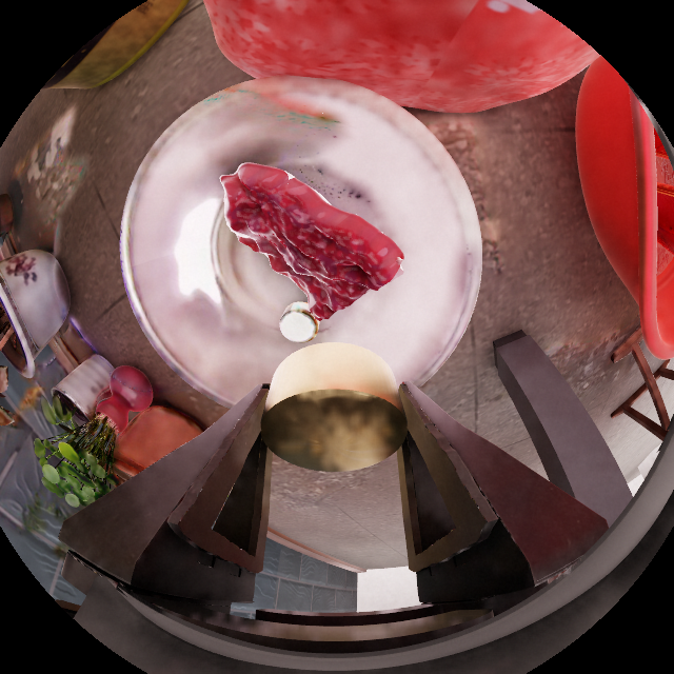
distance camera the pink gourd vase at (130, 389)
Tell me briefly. Somewhere near 0.364 metres.
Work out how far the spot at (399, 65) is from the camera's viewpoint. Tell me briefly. Looks like 0.094 metres.
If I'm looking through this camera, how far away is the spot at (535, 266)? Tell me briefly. About 0.269 metres from the camera.
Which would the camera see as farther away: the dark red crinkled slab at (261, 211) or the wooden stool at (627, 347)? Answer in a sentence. It's the wooden stool.
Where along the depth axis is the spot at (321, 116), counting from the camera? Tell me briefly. Roughly 0.156 metres.
